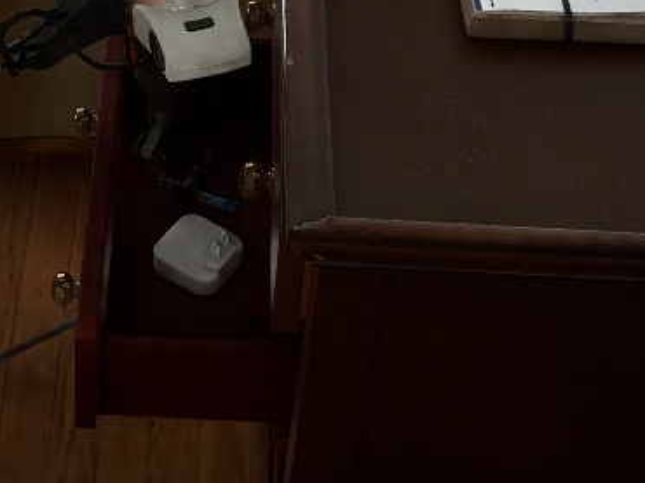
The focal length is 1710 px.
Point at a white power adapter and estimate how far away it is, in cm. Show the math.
Pixel: (190, 258)
Edge pixels: (164, 236), (231, 273)
Size in the image = √((231 − 164)² + (273 − 236)²) = 77 px
True size ≈ 6.2 cm
Depth = focal length × true size / size in the image = 1710 × 6.2 / 77 = 137.7 cm
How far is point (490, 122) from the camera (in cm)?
114.8
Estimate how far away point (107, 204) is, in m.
1.292
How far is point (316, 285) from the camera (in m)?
1.095
